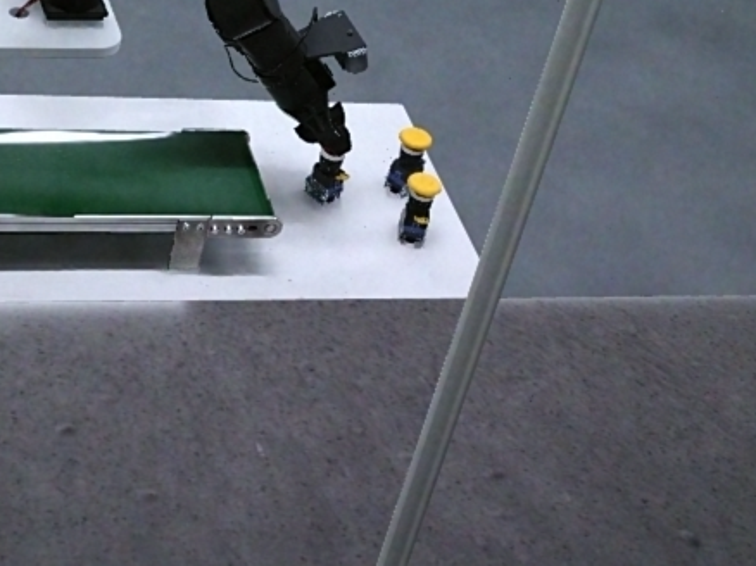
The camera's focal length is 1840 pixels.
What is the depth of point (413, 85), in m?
3.693
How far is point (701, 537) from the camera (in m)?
1.597
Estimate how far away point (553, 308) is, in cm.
182.0
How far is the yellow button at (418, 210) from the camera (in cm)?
210.7
